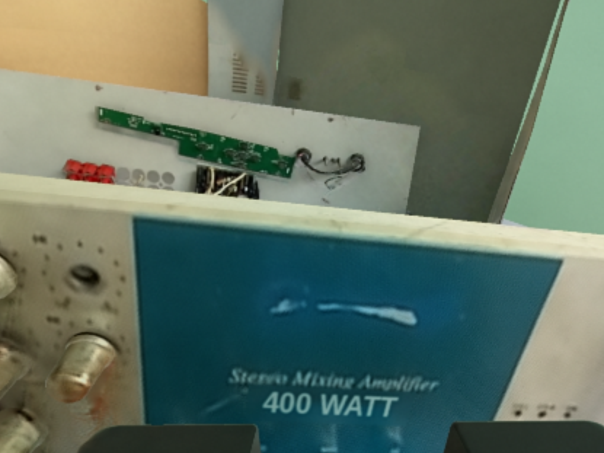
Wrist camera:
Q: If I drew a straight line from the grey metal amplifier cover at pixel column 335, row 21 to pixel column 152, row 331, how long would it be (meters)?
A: 0.59 meters
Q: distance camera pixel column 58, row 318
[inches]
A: 5 inches
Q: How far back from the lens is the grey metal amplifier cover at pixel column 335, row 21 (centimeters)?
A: 63 centimeters
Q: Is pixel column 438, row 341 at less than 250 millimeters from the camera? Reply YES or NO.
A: YES
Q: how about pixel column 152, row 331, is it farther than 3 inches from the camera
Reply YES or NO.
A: YES
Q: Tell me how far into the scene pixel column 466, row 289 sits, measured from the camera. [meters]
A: 0.14 meters
